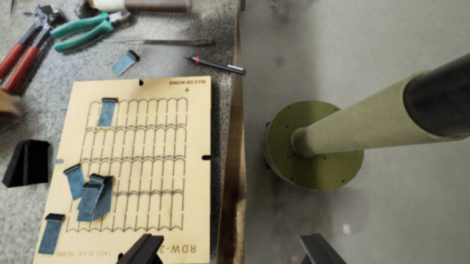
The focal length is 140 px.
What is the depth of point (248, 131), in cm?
127.0
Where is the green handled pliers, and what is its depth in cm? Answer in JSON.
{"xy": [104, 27], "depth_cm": 28.8}
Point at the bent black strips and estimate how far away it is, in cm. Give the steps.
Position in the image: (37, 165)
Opposite edges: (36, 183), (38, 143)
Span in pixels = √((38 − 36)² + (183 − 143)²) = 40 px
Real span ≈ 6.7 cm
Depth = focal length × real span ÷ span in pixels = 140 × 6.7 ÷ 40 = 23.4 cm
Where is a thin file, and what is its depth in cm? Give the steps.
Position in the image: (114, 41)
Opposite edges: (96, 42), (212, 41)
Span in pixels = √((212 − 96)² + (42 − 41)²) = 116 px
Real span ≈ 24.4 cm
Depth = focal length × real span ÷ span in pixels = 140 × 24.4 ÷ 116 = 29.4 cm
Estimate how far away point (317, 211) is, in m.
1.126
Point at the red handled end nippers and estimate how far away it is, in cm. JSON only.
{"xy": [43, 19], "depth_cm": 29.6}
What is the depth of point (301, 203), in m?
1.141
